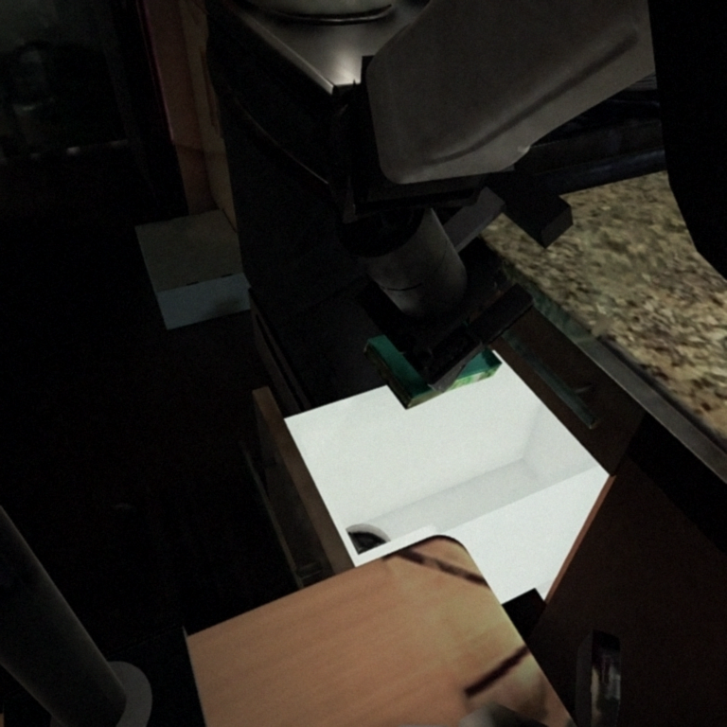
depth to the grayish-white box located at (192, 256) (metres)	1.79
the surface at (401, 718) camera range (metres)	0.34
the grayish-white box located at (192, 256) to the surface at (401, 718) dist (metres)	1.64
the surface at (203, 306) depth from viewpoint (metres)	1.75
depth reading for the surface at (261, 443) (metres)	0.67
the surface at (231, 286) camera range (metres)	1.75
